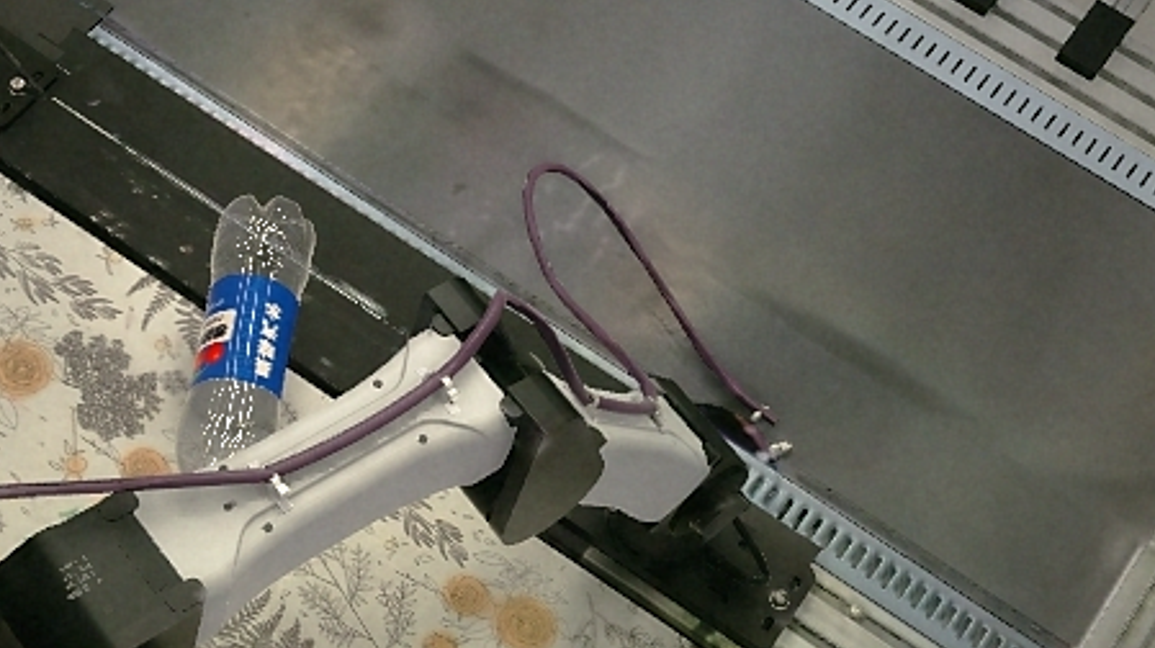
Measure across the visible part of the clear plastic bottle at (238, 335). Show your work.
Physical size ≈ 5.5 cm
Edges: (203, 328), (290, 346)
Apparent size = √((290 - 203)² + (346 - 328)²) = 89 px
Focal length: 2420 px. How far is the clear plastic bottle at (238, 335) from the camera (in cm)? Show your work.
Depth = focal length · physical size / apparent size = 2420 · 5.5 / 89 = 149.6 cm
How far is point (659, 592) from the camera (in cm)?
150.8
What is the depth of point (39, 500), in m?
1.498
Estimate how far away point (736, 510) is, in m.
1.416
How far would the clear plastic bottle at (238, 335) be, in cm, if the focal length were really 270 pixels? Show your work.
Depth = focal length · physical size / apparent size = 270 · 5.5 / 89 = 16.7 cm
